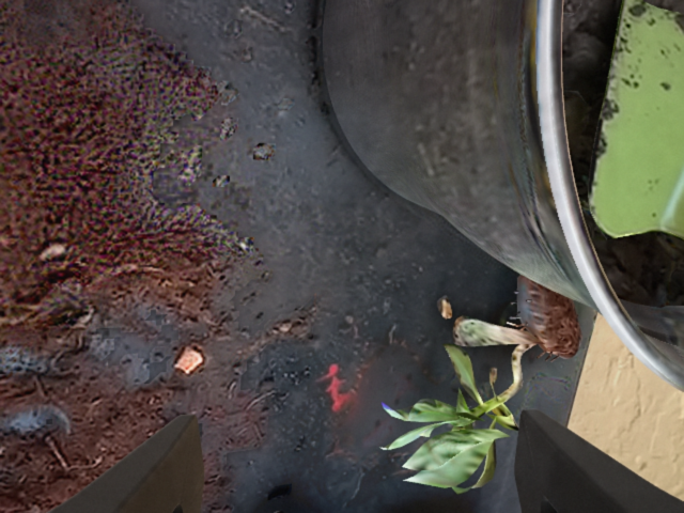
<question>Tell me the distance from the camera to the small plant at (455, 466).</question>
<answer>roughly 15.2 inches</answer>
<question>How far back from the lens is the spot at (584, 110)?</question>
<answer>roughly 10.4 inches</answer>
<question>What depth does the camera see the spot at (114, 180) at?</question>
<answer>roughly 12.9 inches</answer>
<question>Estimate the distance from the camera to the spot at (391, 0).</question>
<answer>roughly 9.6 inches</answer>
<question>hey which is further back, the spot at (306, 382) or the spot at (19, 299)</question>
<answer>the spot at (306, 382)</answer>
<question>What's the camera's distance to the spot at (78, 36)?</question>
<answer>roughly 12.0 inches</answer>
<question>Please give distance of the spot at (78, 36) from the spot at (584, 110).</question>
<answer>roughly 8.9 inches</answer>
